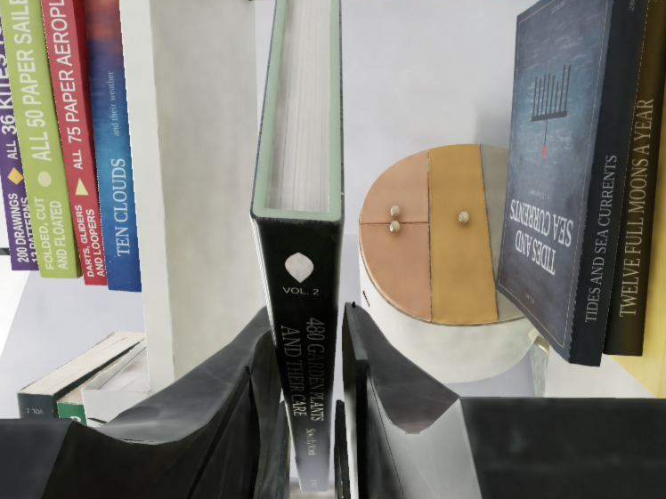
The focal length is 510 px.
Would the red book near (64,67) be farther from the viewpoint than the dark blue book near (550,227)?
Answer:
no
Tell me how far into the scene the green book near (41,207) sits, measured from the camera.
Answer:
~28 cm
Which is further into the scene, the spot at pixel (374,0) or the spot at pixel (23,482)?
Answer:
the spot at pixel (374,0)
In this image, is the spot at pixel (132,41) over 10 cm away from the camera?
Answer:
yes
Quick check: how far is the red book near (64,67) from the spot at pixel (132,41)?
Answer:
~4 cm
